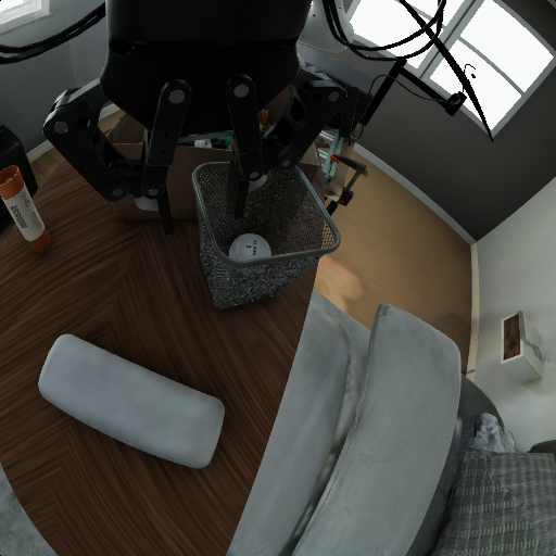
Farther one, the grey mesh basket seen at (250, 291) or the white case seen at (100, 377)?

the grey mesh basket

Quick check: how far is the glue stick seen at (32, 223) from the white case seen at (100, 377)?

~0.169 meters

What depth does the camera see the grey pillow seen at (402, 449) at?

~0.433 meters

